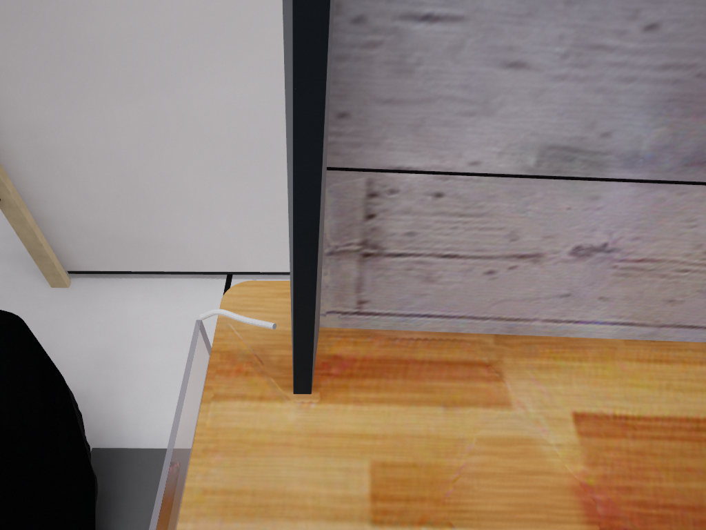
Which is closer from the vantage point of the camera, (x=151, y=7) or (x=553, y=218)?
(x=553, y=218)

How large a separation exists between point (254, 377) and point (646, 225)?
218mm

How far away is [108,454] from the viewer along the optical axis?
3.477 ft

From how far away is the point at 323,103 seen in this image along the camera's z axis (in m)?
0.174

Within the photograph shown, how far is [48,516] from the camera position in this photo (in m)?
0.827

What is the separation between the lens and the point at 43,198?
112.5 centimetres

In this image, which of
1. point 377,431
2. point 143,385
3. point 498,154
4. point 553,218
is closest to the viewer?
point 498,154

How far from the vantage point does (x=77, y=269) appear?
1292mm

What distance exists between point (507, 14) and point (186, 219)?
41.39 inches

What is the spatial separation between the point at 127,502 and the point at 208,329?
0.375 metres

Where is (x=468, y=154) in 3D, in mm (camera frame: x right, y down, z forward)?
(49, -47, 240)

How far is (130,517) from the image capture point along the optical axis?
3.239 ft

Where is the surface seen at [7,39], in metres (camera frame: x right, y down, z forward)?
(-0.531, -0.346, 0.874)

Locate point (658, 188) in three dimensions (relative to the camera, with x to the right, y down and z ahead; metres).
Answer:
(0.134, -0.034, 0.249)

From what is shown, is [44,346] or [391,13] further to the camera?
[44,346]

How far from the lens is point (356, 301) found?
32.2 cm

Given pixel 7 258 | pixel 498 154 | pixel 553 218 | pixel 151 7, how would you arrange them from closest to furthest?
pixel 498 154
pixel 553 218
pixel 151 7
pixel 7 258

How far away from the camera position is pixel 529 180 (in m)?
0.249

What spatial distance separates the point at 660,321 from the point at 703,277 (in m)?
0.040

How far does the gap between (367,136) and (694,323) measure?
0.225 m

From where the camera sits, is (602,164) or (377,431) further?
(377,431)

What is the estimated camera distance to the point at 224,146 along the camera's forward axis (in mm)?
1026

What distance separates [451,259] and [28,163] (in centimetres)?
102.7
